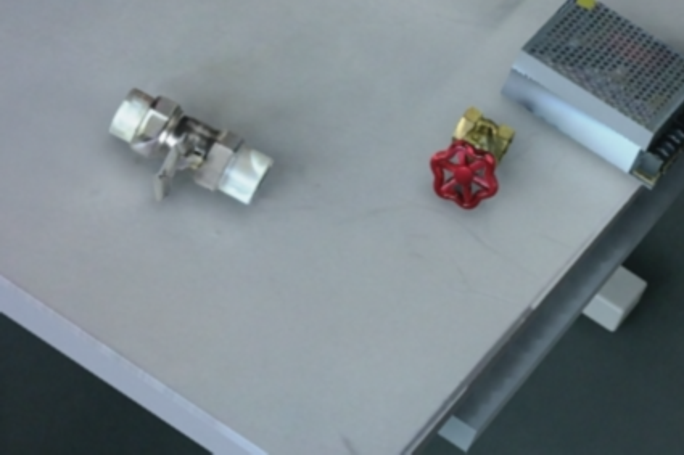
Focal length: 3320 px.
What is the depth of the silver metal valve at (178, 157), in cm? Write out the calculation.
Physical size ≈ 9.9 cm
Endpoints: (111, 122), (254, 197)
Size in the image = √((254 - 111)² + (197 - 122)²) = 161 px
Depth = focal length · physical size / size in the image = 3320 · 9.9 / 161 = 204.1 cm
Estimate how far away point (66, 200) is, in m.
2.00
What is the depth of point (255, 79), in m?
2.15
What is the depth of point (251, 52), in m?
2.17
